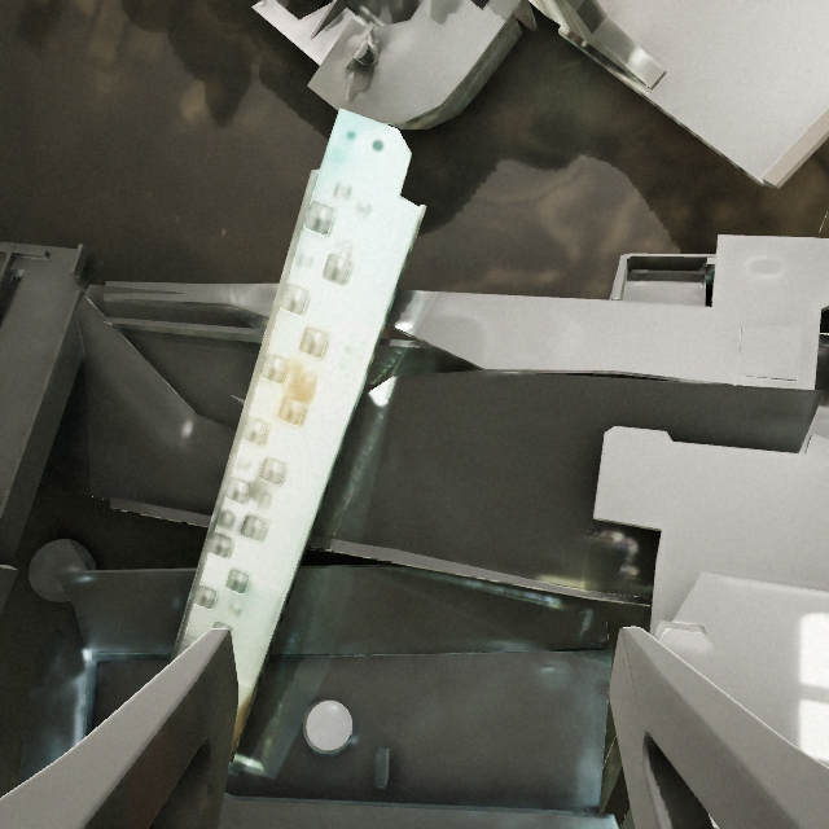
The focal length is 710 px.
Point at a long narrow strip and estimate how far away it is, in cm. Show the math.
Pixel: (275, 530)
Endpoints: (239, 419), (340, 453)
Apparent size = √((340 - 239)² + (453 - 419)²) = 107 px
Physical size ≈ 3.8 cm
Depth = focal length × physical size / apparent size = 710 × 3.8 / 107 = 25.2 cm
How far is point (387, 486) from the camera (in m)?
0.26
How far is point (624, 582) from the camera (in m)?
0.24
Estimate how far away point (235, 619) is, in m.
0.28
